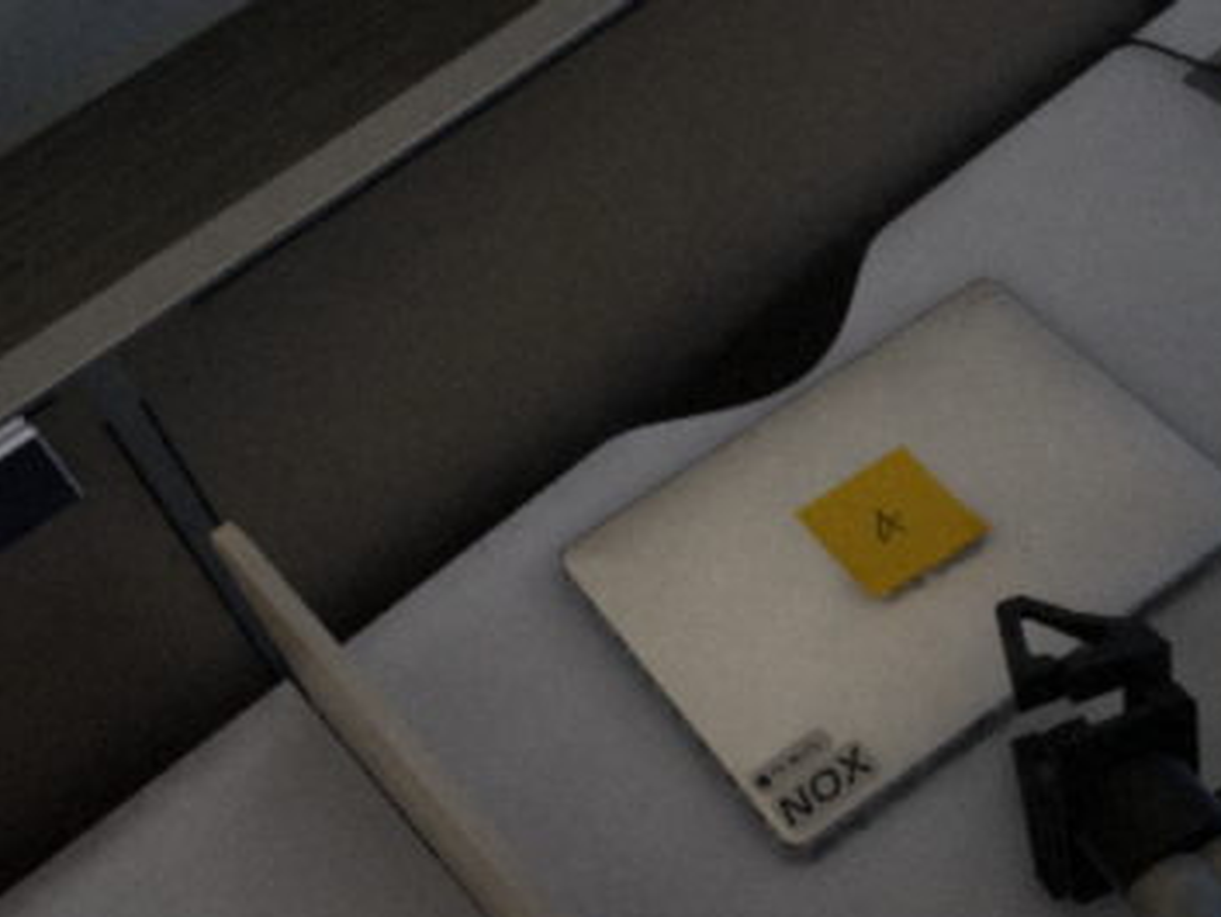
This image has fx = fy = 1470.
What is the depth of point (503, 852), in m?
0.559
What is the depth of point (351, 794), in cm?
78.6
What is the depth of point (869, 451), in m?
0.846
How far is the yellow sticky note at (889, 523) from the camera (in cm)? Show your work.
Real span: about 7.7 cm
Edge pixels: (834, 560), (943, 487)
Apparent span = sqrt((943 - 834)^2 + (560 - 487)^2) = 131 px
Distance from the camera = focal length * real span / apparent span = 1470 * 7.7 / 131 = 86.4 cm
